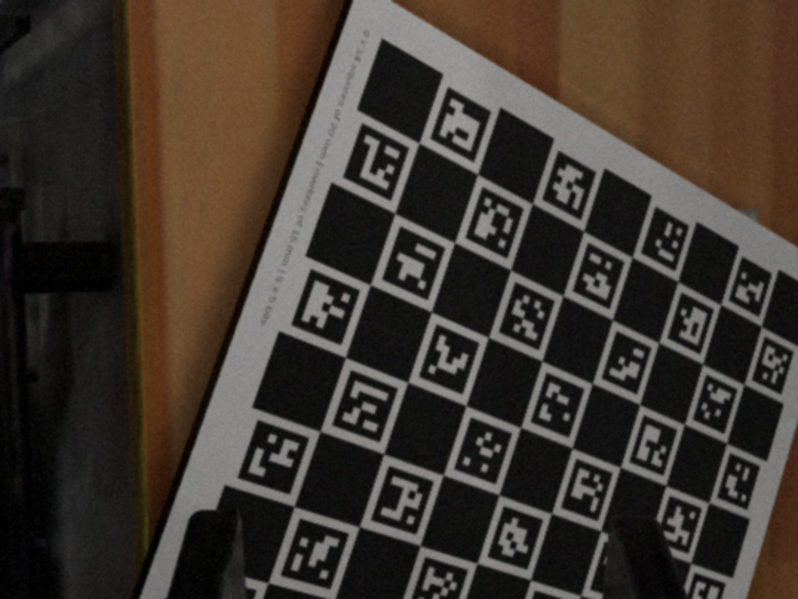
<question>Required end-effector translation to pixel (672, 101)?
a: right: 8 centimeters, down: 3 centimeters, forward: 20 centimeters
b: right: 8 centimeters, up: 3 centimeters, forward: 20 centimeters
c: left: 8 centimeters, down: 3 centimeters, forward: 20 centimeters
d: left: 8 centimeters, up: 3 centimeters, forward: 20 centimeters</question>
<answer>b</answer>
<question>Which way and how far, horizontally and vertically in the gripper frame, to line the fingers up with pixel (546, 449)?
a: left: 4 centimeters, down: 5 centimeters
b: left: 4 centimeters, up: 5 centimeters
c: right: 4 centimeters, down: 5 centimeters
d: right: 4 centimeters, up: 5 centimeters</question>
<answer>c</answer>
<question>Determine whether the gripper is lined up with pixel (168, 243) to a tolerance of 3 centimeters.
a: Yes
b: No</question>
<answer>b</answer>
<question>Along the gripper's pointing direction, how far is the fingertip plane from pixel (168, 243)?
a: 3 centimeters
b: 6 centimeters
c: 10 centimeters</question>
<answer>c</answer>
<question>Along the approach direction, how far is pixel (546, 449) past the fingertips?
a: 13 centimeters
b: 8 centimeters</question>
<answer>a</answer>
